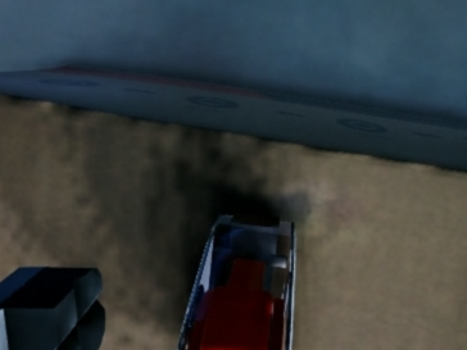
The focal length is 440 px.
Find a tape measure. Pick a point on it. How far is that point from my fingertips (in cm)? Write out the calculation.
Where the fingertips would meet: pixel (289, 295), depth ≈ 9.2 cm
Tape measure: pixel (225, 291), depth ≈ 10.4 cm
Forward = object depth - fingertip depth = 10.4 - 9.2 = 1.2 cm
Right of the fingertips ≈ -1.5 cm
Down from the fingertips ≈ 0.4 cm
Total distance = √(forward² + right² + down²) = √(1.2² + (-1.5)² + 0.4²) = 2.0 cm
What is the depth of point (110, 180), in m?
0.14
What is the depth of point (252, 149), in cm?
13.4
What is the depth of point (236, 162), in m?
0.13
